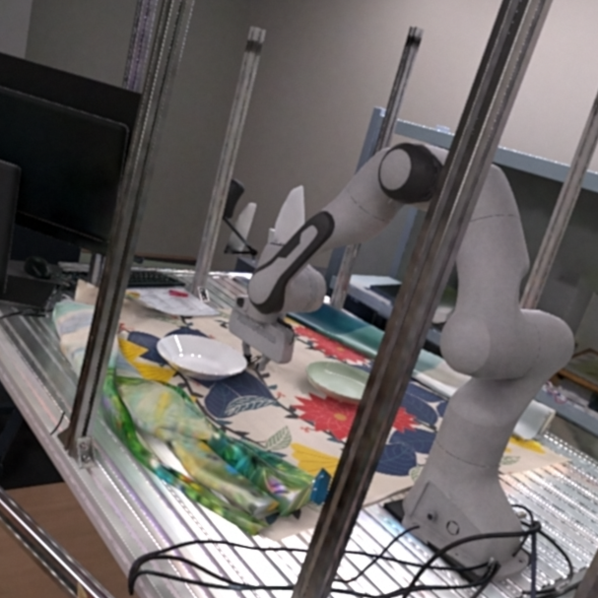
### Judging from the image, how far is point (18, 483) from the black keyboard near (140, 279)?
0.80 m.

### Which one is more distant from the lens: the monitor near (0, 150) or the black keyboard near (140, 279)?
The black keyboard.

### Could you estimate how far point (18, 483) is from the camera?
2.13 m.

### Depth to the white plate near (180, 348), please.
1.56 m.

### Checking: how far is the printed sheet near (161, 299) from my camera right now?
1.87 m.

